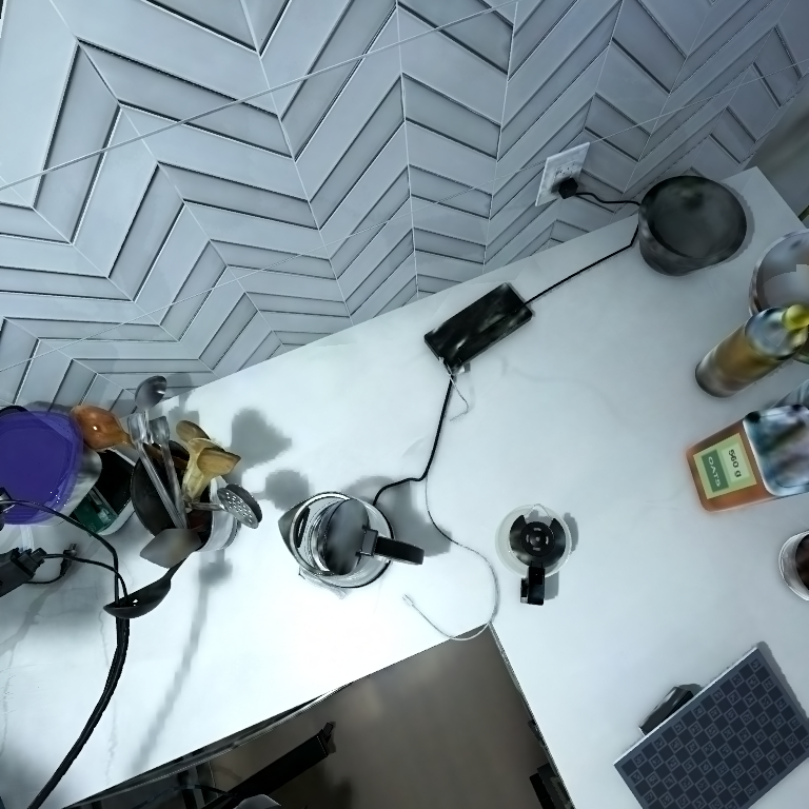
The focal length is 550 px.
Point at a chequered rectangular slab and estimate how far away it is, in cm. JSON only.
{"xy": [728, 738], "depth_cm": 85.9}
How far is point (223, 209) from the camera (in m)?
0.734
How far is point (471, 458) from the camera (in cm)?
106.6
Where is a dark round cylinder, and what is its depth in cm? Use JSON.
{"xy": [706, 222], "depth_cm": 113.7}
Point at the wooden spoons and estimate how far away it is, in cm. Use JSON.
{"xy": [214, 465], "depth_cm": 86.6}
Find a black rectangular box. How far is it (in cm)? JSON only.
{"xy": [474, 320], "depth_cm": 112.1}
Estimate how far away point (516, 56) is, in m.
0.695
